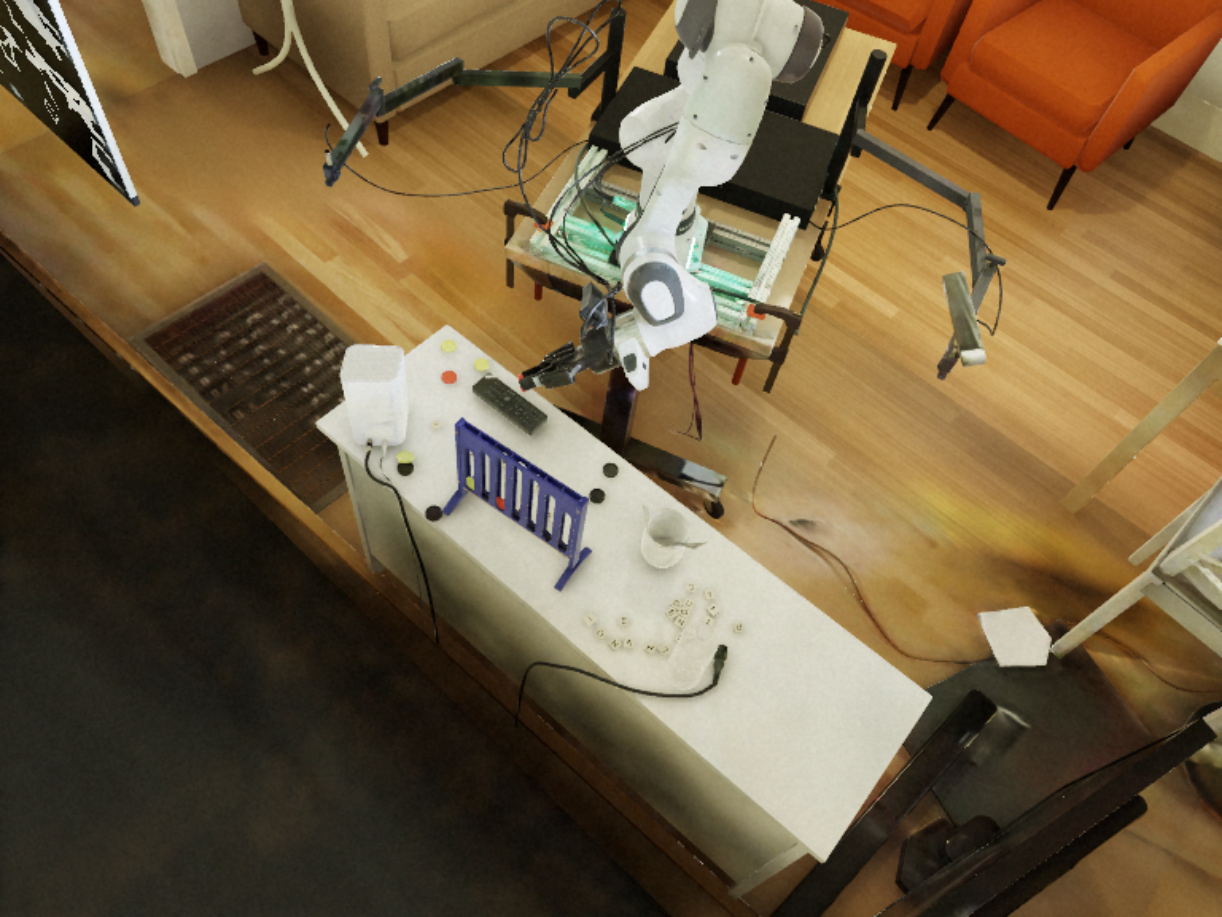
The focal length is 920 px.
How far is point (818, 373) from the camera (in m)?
2.827
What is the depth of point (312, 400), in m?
2.587
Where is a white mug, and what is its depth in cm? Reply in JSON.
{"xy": [673, 524], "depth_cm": 170.9}
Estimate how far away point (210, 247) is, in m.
2.857
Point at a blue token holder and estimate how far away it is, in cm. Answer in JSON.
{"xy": [552, 487], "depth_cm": 150.5}
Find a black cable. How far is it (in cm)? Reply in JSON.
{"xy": [721, 656], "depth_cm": 161.2}
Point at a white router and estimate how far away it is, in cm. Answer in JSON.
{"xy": [371, 386], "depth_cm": 162.8}
